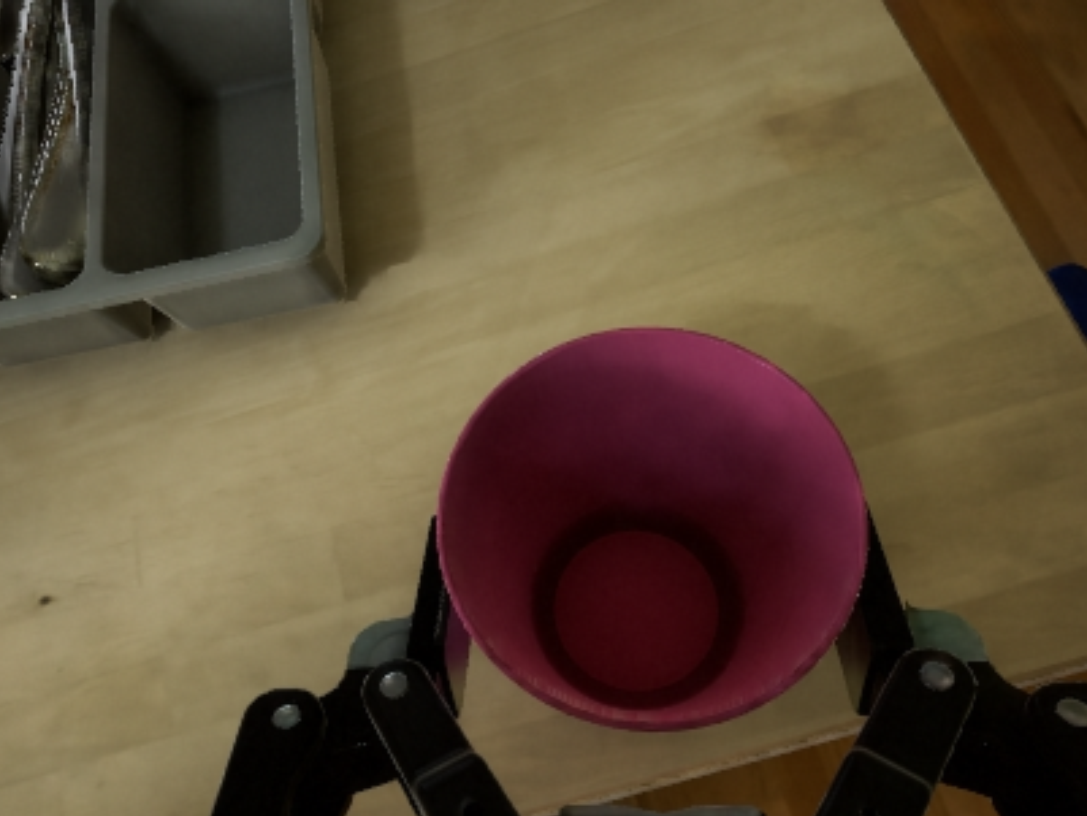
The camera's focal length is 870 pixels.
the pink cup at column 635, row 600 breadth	7.8cm
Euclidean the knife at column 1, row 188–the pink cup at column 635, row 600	25.2cm
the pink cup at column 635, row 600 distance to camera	23.4cm
